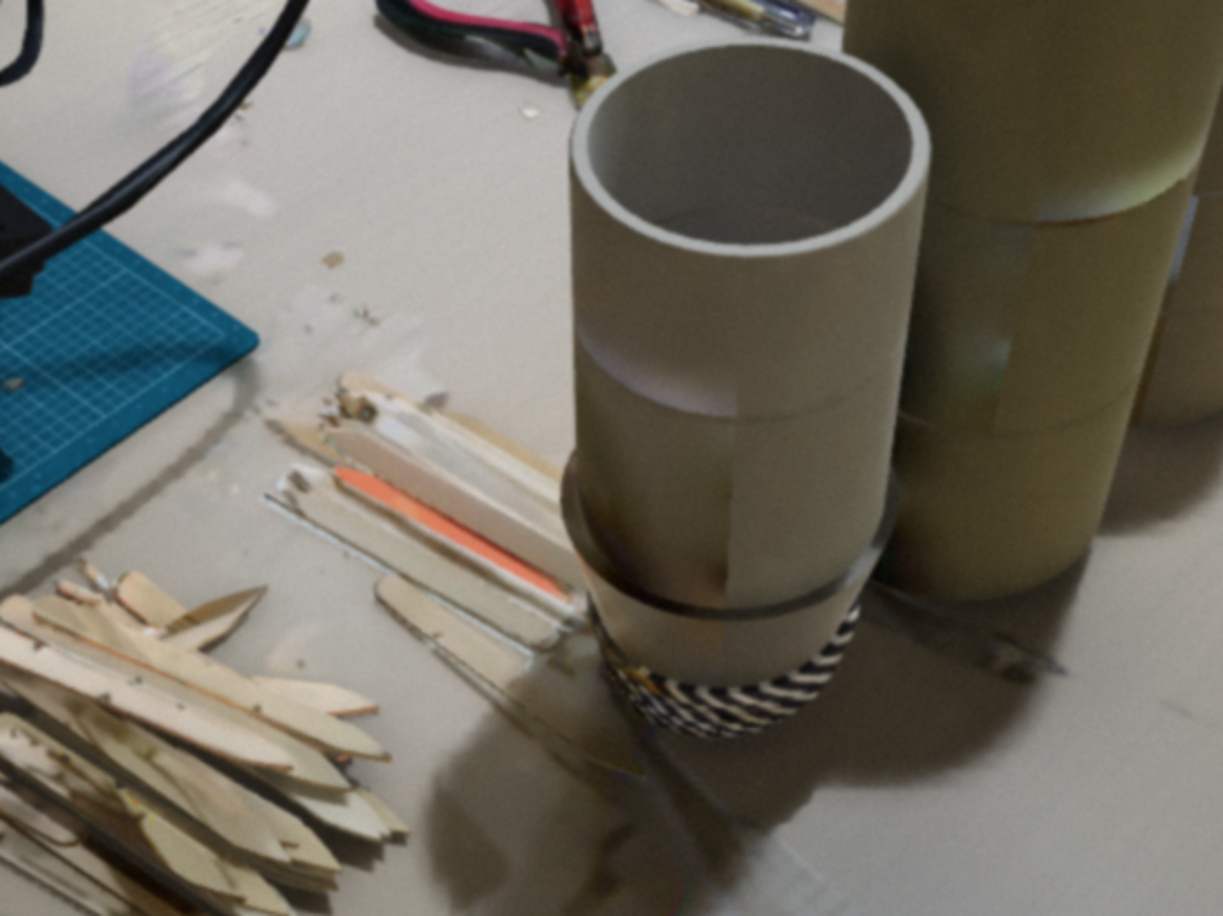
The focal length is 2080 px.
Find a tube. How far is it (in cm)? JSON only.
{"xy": [679, 274], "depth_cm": 44.0}
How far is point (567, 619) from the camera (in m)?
0.60
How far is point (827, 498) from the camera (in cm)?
49.5
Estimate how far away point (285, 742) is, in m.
0.55
